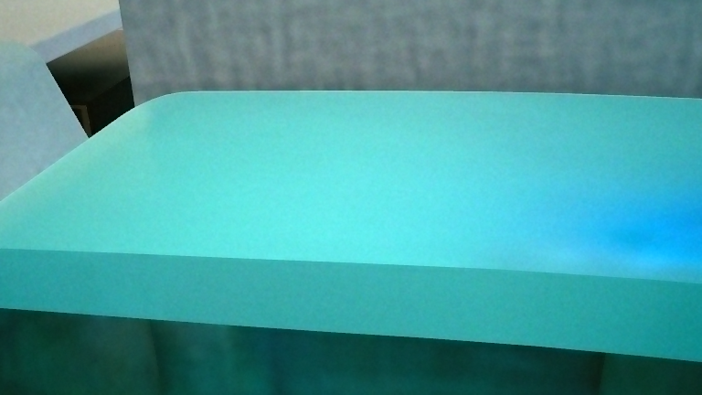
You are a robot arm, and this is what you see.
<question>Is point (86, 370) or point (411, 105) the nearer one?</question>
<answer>Point (411, 105)</answer>
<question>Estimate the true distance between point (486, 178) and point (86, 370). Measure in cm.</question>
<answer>12.7 cm</answer>
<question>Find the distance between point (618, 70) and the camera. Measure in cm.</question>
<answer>17.8 cm</answer>
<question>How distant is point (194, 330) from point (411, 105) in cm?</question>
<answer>11.4 cm</answer>
